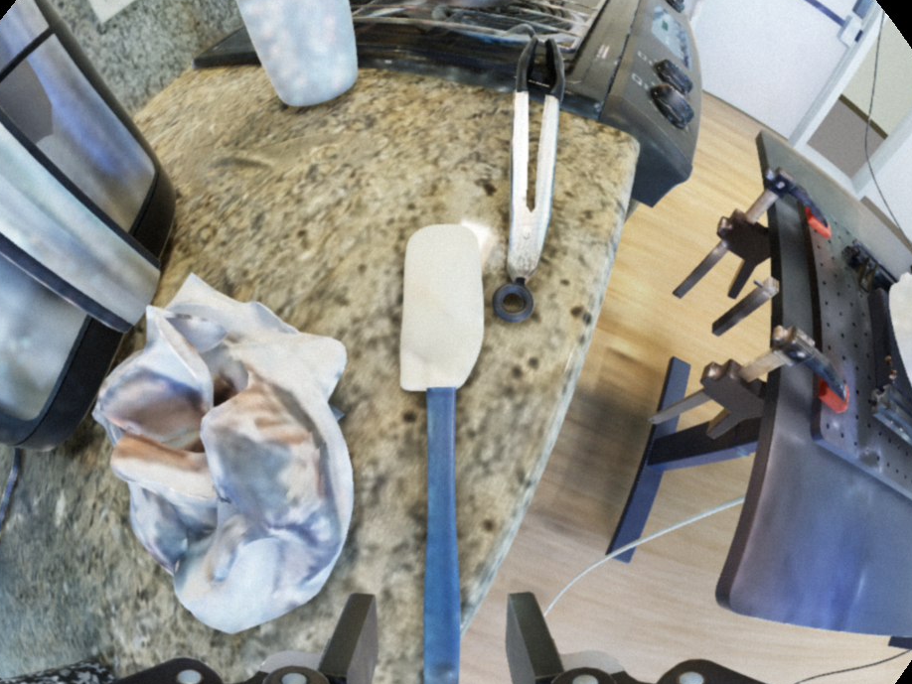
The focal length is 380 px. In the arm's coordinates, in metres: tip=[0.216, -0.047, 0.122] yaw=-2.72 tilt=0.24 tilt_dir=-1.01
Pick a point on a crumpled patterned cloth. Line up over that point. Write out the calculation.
Crumpled patterned cloth: pixel (241, 475)
Going straight down, the gripper lands at: (448, 570)
Gap right in the picture: about -0.068 m
Gap up in the picture: about 0.039 m
Picture right, in the arm's axes = (cos(yaw), sin(yaw)) = (cos(-2.72), sin(-2.72)) = (-0.912, -0.409)
Picture up, in the arm's axes = (-sin(yaw), cos(yaw)) = (0.409, -0.912)
Move = gap right * picture right + gap up * picture up = -0.068 * (-0.912, -0.409) + 0.039 * (0.409, -0.912) = (0.078, -0.008) m
Goal = tip + move = (0.216, -0.047) + (0.078, -0.008) = (0.294, -0.055) m
Distance to move = sqrt(0.078^2 + (-0.008)^2) = 0.078 m
Lined up to begin with (within 0.02 m)? 0.078 >= 0.02, so no
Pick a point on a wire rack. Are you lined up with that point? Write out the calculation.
Wire rack: pixel (530, 29)
Going straight down, the gripper lands at: (448, 570)
Gap right in the picture: about 0.076 m
Gap up in the picture: about 0.412 m
Picture right, in the arm's axes = (cos(yaw), sin(yaw)) = (cos(-2.72), sin(-2.72)) = (-0.912, -0.409)
Picture up, in the arm's axes = (-sin(yaw), cos(yaw)) = (0.409, -0.912)
Move = gap right * picture right + gap up * picture up = 0.076 * (-0.912, -0.409) + 0.412 * (0.409, -0.912) = (0.099, -0.407) m
Goal = tip + move = (0.216, -0.047) + (0.099, -0.407) = (0.315, -0.454) m
Distance to move = sqrt(0.099^2 + (-0.407)^2) = 0.419 m
Lined up (within 0.02 m)? 0.419 >= 0.02, so no
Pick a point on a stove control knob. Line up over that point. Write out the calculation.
Stove control knob: pixel (674, 106)
Going straight down, the gripper lands at: (448, 570)
Gap right in the picture: about 0.221 m
Gap up in the picture: about 0.363 m
Picture right, in the arm's axes = (cos(yaw), sin(yaw)) = (cos(-2.72), sin(-2.72)) = (-0.912, -0.409)
Picture up, in the arm's axes = (-sin(yaw), cos(yaw)) = (0.409, -0.912)
Move = gap right * picture right + gap up * picture up = 0.221 * (-0.912, -0.409) + 0.363 * (0.409, -0.912) = (-0.053, -0.421) m
Goal = tip + move = (0.216, -0.047) + (-0.053, -0.421) = (0.163, -0.468) m
Distance to move = sqrt((-0.053)^2 + (-0.421)^2) = 0.424 m
Lined up to begin with (within 0.02 m)? 0.424 >= 0.02, so no
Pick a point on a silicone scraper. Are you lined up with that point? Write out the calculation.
Silicone scraper: pixel (443, 295)
Going straight down, the gripper lands at: (448, 570)
Gap right in the picture: about -0.003 m
Gap up in the picture: about 0.137 m
Picture right, in the arm's axes = (cos(yaw), sin(yaw)) = (cos(-2.72), sin(-2.72)) = (-0.912, -0.409)
Picture up, in the arm's axes = (-sin(yaw), cos(yaw)) = (0.409, -0.912)
Move = gap right * picture right + gap up * picture up = -0.003 * (-0.912, -0.409) + 0.137 * (0.409, -0.912) = (0.059, -0.124) m
Goal = tip + move = (0.216, -0.047) + (0.059, -0.124) = (0.275, -0.171) m
Distance to move = sqrt(0.059^2 + (-0.124)^2) = 0.137 m
Lined up (within 0.02 m)? 0.137 >= 0.02, so no
